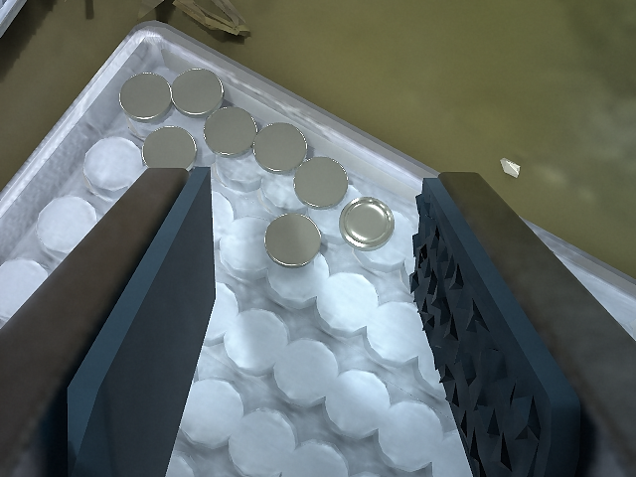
**Question:** What's the range from the camera to the white tray at (364, 166) in m?
**Answer:** about 0.142m

**Question:** Note to self: check how much farther the silver button battery at (297, 244) is from the camera than the surface at (443, 181). Use m.
**Answer:** about 0.045m

**Question:** What's the depth of the surface at (212, 328) in this frame in m?
**Answer:** about 0.131m

**Question:** What's the range from the camera to the surface at (452, 420) in m?
**Answer:** about 0.130m

**Question:** Would you say the surface at (237, 433) or the surface at (136, 235) is farther from the camera?
**Answer:** the surface at (237, 433)

**Question:** Please report the distance between the lens and the surface at (238, 238). Use m.
**Answer:** about 0.137m

